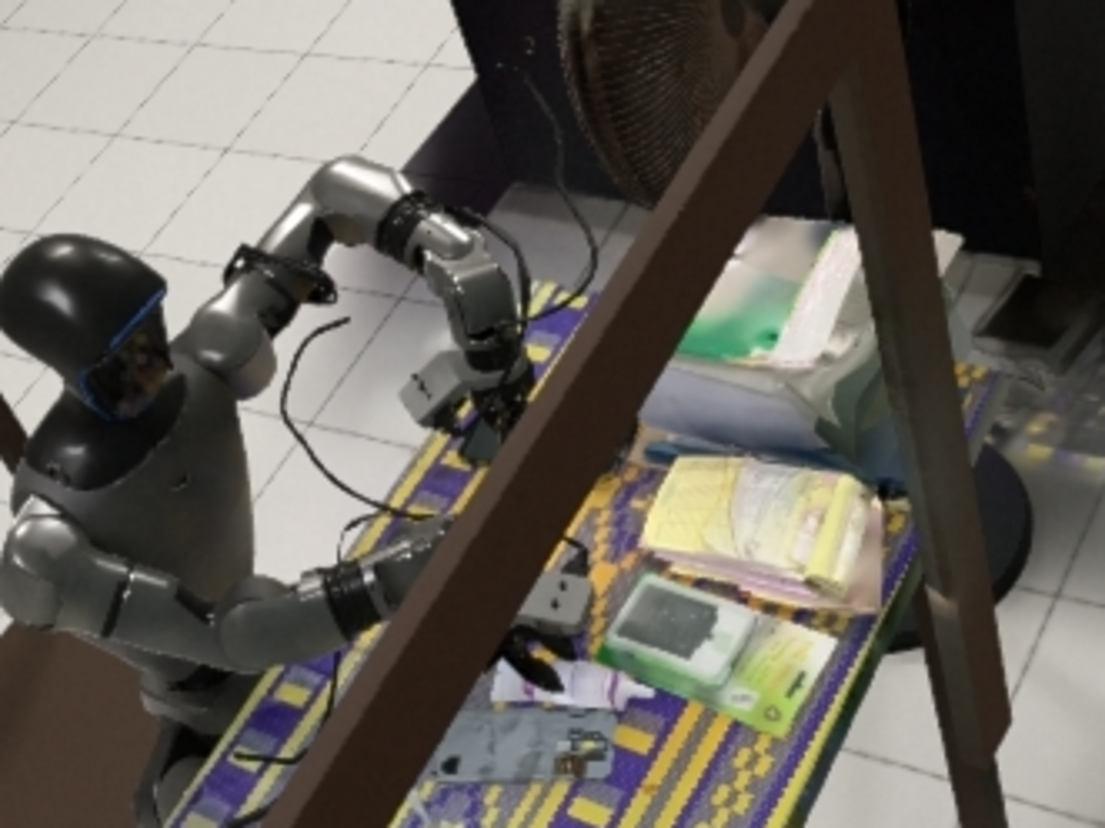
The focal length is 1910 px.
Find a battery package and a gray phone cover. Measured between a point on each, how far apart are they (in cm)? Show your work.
Battery package: at (729, 646), depth ≈ 165.5 cm
Gray phone cover: at (465, 752), depth ≈ 168.4 cm
Gap across the image ≈ 24.6 cm
Depth gap = 168.4 - 165.5 = 2.9 cm
Total distance = √(gap across the image² + depth gap²) = √(24.6² + 2.9²) = 24.8 cm
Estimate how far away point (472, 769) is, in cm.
166.9
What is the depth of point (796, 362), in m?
1.70
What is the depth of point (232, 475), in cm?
169.6
